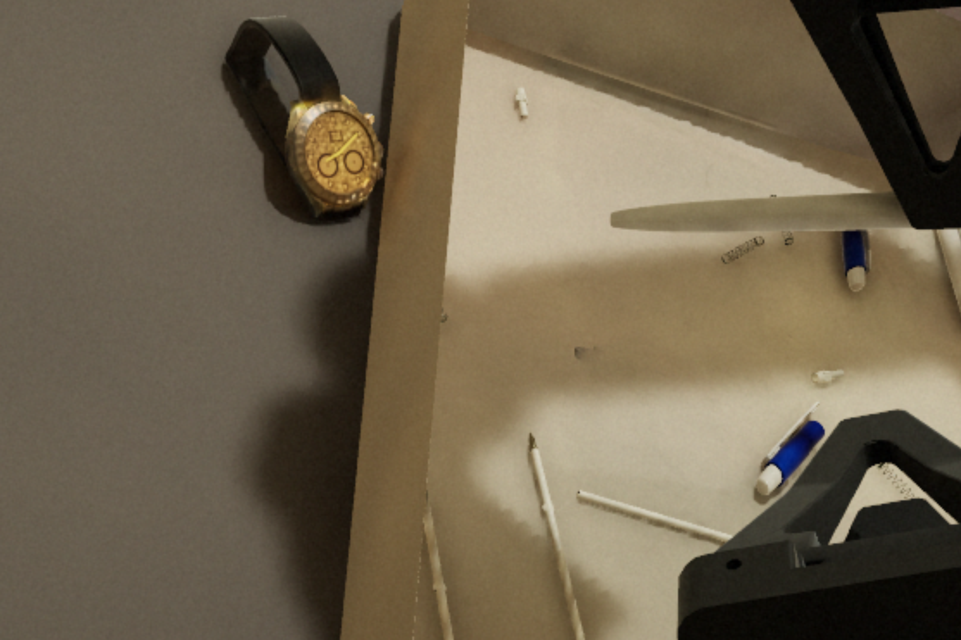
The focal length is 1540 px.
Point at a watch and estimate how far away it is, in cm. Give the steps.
Location: (347, 171)
Edge pixels: (259, 17), (365, 208)
Size in the image = sqrt((365 - 259)^2 + (208 - 17)^2) = 218 px
Real size: about 8.7 cm
Distance from the camera = focal length * real size / size in the image = 1540 * 8.7 / 218 = 61.5 cm
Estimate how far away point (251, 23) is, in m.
0.61
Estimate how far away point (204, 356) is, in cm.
53.6
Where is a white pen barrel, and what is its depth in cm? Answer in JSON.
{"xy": [668, 214], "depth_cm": 43.7}
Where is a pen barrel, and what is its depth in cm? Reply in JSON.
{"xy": [949, 247], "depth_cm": 75.7}
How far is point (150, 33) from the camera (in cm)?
62.7
